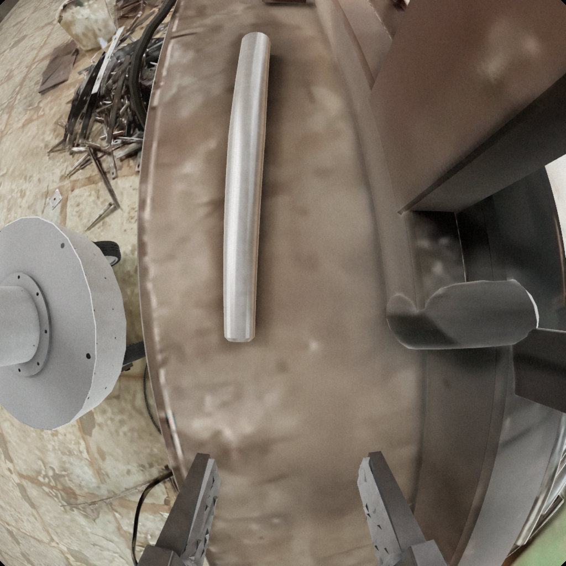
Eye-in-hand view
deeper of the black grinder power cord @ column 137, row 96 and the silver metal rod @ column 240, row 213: the black grinder power cord
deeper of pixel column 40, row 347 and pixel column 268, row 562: pixel column 40, row 347
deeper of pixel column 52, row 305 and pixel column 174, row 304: pixel column 52, row 305
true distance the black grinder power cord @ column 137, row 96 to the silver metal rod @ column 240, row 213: 15.2 cm
